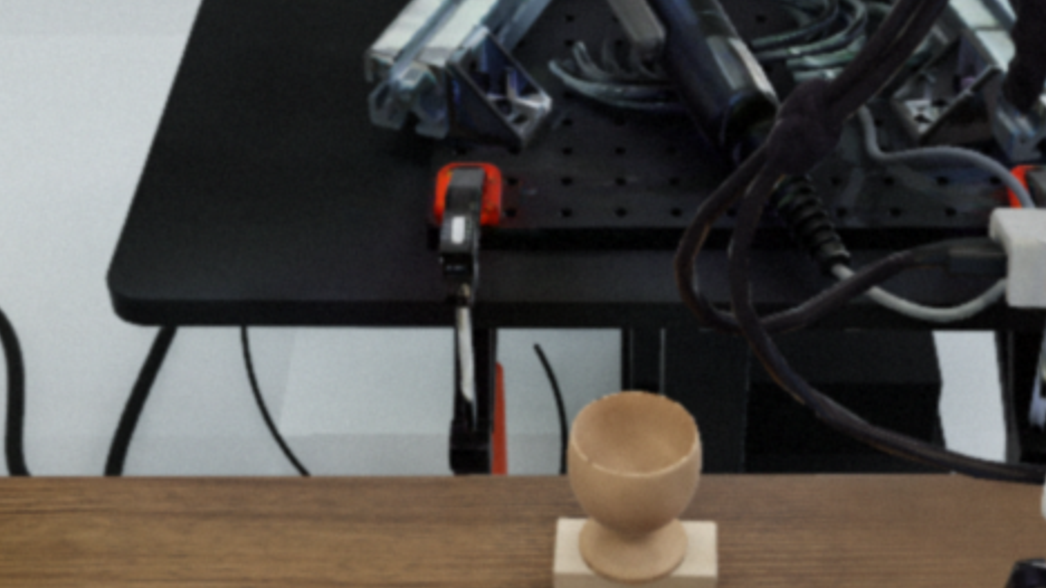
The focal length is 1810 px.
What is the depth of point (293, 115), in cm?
91.0
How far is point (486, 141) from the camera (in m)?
0.87
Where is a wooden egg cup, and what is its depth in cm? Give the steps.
Position in the image: (638, 539)
Edges: (634, 391), (634, 585)
Apparent size = 585 - 391 = 194 px
Physical size ≈ 7.1 cm
Distance = focal length · physical size / apparent size = 1810 · 7.1 / 194 = 66.2 cm
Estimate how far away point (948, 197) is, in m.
0.85
